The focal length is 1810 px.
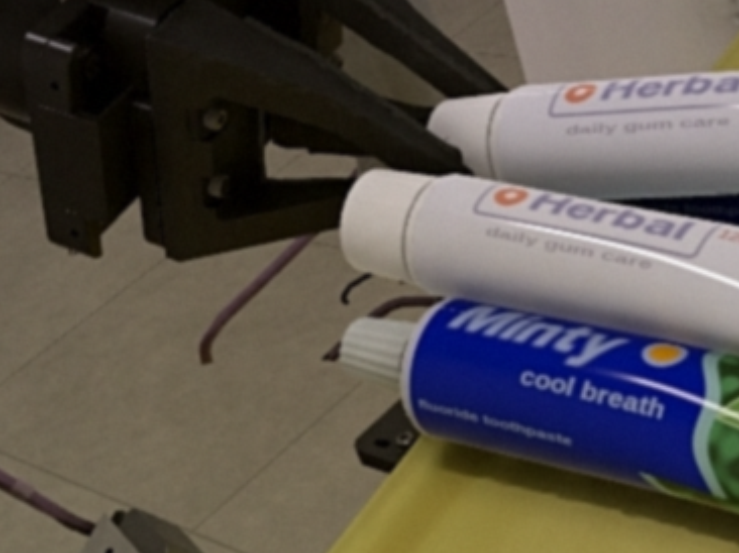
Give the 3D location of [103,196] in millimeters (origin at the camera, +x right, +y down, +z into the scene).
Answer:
(-65, -19, 442)

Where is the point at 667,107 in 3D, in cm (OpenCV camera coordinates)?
(6.6, -3.7, 40.2)

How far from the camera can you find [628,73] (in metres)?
1.132

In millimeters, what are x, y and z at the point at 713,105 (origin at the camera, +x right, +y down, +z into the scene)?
(75, -37, 396)

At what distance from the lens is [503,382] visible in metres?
0.381

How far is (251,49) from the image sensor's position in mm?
428

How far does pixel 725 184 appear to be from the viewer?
1.310 feet

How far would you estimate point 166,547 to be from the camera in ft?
2.350

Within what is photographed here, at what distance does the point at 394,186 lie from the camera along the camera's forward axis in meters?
0.413

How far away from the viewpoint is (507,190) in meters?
0.399

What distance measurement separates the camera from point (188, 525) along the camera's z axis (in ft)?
7.685

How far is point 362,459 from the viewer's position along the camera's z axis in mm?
949
